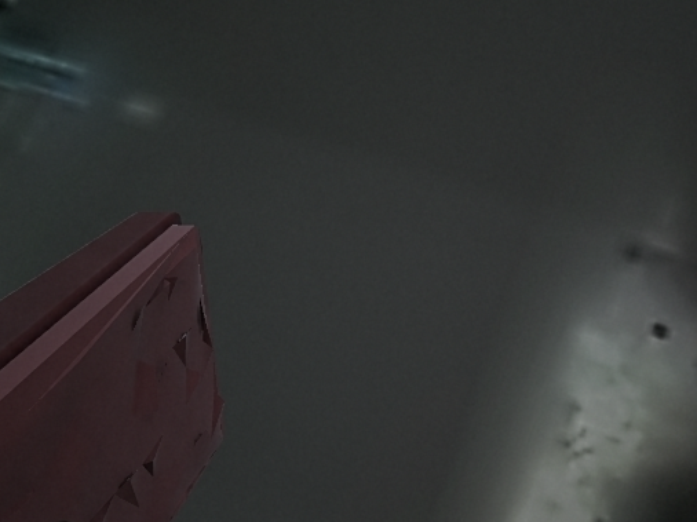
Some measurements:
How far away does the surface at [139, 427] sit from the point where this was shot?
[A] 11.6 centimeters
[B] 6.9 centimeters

B

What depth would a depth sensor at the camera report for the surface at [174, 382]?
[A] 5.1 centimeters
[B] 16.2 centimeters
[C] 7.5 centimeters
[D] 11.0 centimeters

C

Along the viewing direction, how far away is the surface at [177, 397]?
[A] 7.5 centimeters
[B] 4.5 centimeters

A

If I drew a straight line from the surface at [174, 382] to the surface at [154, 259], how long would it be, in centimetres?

1.0 centimeters

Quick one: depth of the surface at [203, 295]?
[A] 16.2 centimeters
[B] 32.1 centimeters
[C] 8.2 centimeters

C

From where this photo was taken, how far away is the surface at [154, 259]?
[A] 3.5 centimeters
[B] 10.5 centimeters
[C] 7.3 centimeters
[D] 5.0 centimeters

C

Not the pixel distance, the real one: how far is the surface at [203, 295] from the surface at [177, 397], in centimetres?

1.1 centimeters

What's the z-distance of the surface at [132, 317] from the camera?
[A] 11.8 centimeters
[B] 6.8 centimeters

B

